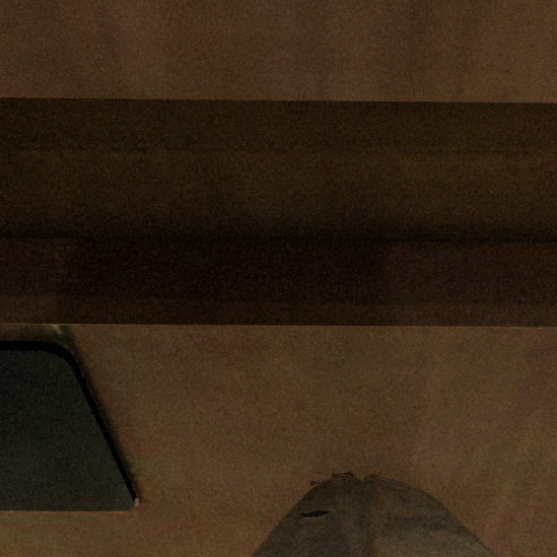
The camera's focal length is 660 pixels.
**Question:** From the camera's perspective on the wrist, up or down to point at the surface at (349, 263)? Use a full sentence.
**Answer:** Going by the hand-eye camera, the hand must shift toward the surface at (349, 263) up.

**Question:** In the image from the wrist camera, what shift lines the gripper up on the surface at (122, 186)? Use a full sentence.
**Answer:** In its own frame, the gripper should go toward the surface at (122, 186) by 3.5 cm to the left and 4.4 cm up.

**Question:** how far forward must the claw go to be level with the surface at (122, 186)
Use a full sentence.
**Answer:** Counting only the direction the gripper points, the surface at (122, 186) is ahead of the jaw tips by 1.4 cm.

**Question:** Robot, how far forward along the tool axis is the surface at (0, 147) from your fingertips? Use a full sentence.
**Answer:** Looking down the gripper's axis, the fingertips are behind the surface at (0, 147) by 0.9 cm.

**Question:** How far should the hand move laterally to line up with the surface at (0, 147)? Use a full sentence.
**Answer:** The sideways correction needed to align the end effector with the surface at (0, 147) is 5.1 cm to the left.

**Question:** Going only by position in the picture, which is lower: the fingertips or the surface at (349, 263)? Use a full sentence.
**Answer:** In the picture, the fingertips appear lower than the surface at (349, 263).

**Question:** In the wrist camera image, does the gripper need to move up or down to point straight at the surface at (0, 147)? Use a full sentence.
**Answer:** In the camera picture, the jaws need to travel toward the surface at (0, 147) by going up.

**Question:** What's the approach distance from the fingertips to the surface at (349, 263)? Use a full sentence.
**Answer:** For the fingertips to be even with the surface at (349, 263), the arm must advance 1.4 cm.

